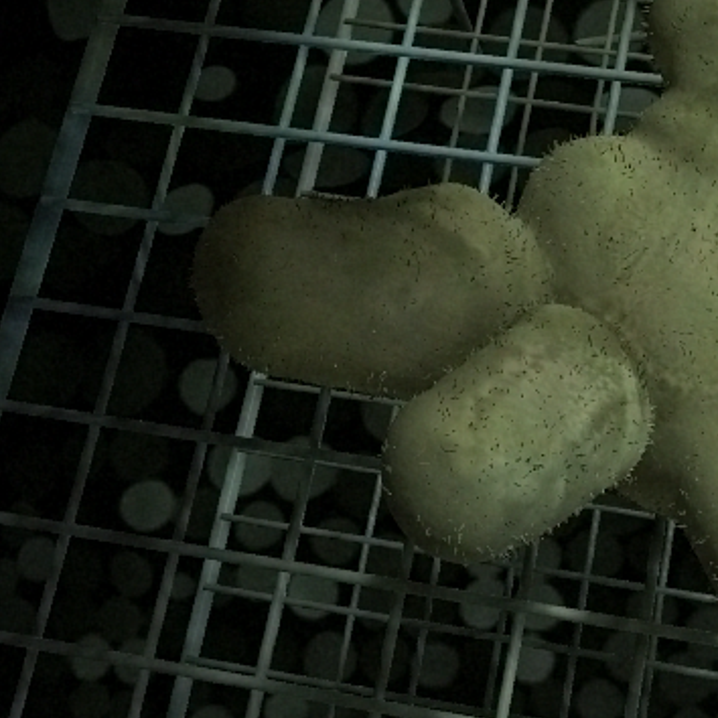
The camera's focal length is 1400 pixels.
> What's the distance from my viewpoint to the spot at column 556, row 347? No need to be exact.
10 in.
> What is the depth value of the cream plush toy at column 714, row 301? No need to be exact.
10 in.
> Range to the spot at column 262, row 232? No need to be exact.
10 in.
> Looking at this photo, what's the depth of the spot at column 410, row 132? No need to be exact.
30 in.
